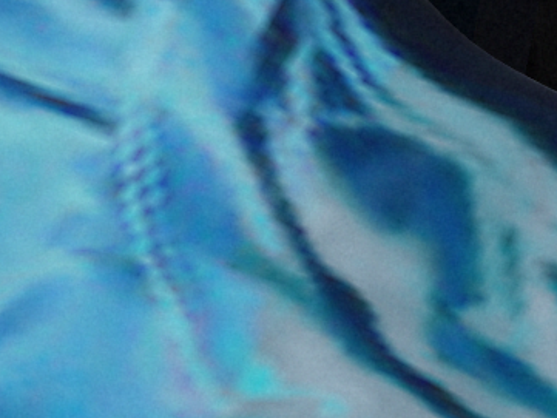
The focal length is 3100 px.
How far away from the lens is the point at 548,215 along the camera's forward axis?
615 mm

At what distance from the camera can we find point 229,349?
0.590 m

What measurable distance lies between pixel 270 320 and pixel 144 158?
4.6 centimetres

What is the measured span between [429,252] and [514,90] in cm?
4.5

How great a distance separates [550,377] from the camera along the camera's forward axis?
59.4cm

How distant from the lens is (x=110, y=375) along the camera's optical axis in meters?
0.588

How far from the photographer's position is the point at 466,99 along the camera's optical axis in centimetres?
63.0

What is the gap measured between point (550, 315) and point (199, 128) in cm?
7.9

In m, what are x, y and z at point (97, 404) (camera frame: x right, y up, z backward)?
(-0.034, -0.037, -0.585)

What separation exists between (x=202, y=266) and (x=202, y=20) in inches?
2.26

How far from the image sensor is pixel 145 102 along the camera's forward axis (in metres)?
0.623

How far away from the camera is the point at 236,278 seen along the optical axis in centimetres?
59.8

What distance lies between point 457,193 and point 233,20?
58 millimetres

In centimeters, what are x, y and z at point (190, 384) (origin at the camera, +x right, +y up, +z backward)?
(-1.7, -3.3, -58.8)

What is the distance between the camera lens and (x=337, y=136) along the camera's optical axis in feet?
2.039

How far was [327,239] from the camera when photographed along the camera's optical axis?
0.606m

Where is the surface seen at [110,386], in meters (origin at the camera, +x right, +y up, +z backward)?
(-0.032, -0.034, -0.587)
